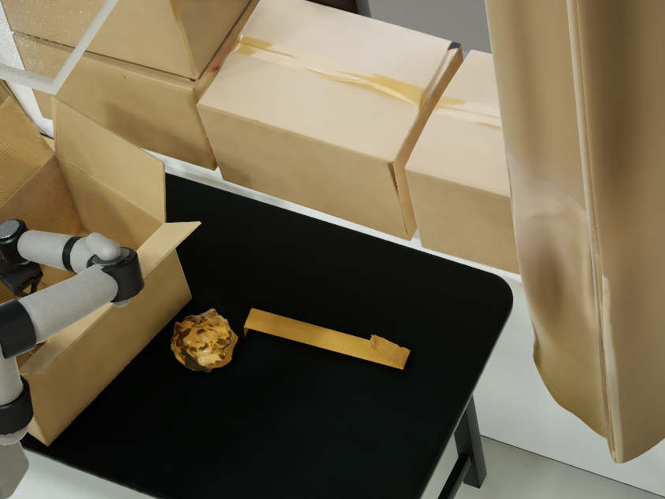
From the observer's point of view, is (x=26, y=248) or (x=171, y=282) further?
(x=171, y=282)

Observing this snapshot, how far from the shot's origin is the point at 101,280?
152.24 inches

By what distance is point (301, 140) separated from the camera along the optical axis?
430.9 cm

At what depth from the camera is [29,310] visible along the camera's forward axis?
3790 millimetres

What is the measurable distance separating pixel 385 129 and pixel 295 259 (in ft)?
1.376

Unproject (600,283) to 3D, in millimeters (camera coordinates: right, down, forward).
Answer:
(454, 58, 3977)

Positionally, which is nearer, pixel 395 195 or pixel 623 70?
pixel 623 70

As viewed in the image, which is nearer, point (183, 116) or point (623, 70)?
point (623, 70)

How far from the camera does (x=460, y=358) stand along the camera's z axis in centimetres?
439.0

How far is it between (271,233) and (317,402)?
412 mm

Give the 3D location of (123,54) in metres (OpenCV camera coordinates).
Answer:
(-0.396, -0.368, 4.429)

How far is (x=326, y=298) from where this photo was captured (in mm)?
4513

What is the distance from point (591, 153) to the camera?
364.9 centimetres

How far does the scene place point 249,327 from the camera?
4453 mm

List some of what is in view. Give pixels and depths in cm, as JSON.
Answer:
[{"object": "brown tape strip", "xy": [379, 347], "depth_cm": 434.6}]

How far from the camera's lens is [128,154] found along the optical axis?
4.321 meters

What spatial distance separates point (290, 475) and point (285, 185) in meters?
0.569

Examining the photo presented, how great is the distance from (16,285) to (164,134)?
1.654ft
